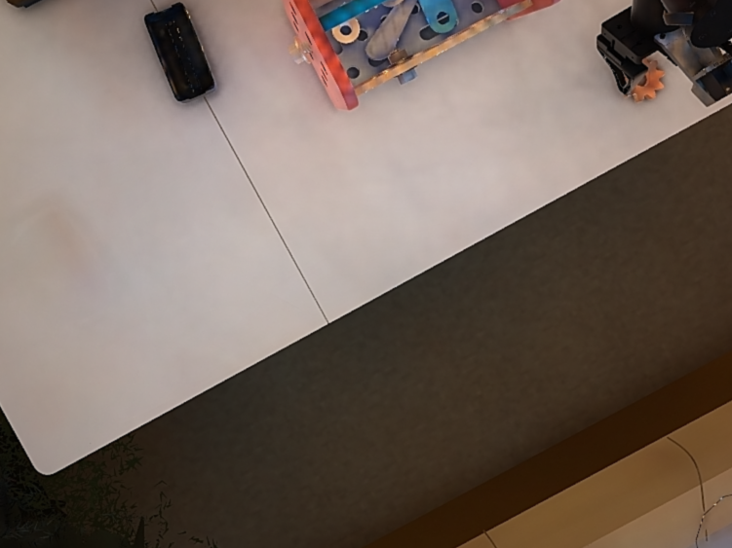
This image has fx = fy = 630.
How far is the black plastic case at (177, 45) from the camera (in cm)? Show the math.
Real size ≈ 11.3 cm
Edge pixels: (163, 10), (198, 98)
Size in pixels = √((198 − 163)² + (98 − 10)²) = 95 px
Distance from the camera = focal length × real size / size in pixels = 630 × 11.3 / 95 = 74.9 cm
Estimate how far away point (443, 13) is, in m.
0.759
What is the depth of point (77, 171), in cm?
76.9
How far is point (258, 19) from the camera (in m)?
0.772
